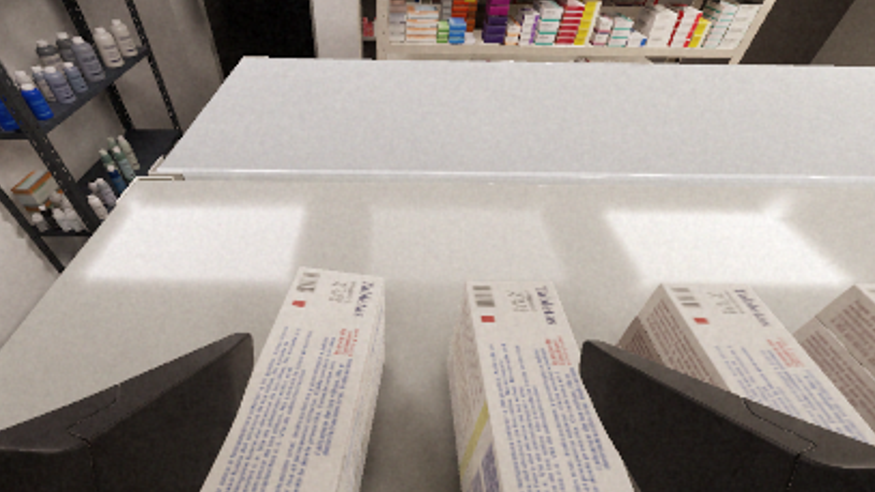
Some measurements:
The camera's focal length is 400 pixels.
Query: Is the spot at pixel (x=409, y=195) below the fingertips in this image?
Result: No.
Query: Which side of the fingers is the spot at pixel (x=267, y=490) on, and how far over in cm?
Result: 4.6 cm left.
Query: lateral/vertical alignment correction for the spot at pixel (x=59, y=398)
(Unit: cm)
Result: 19.5 cm left / 8.7 cm down.
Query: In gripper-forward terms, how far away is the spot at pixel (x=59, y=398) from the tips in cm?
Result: Approx. 10.3 cm.
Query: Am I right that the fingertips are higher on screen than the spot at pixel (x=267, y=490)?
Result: Yes.
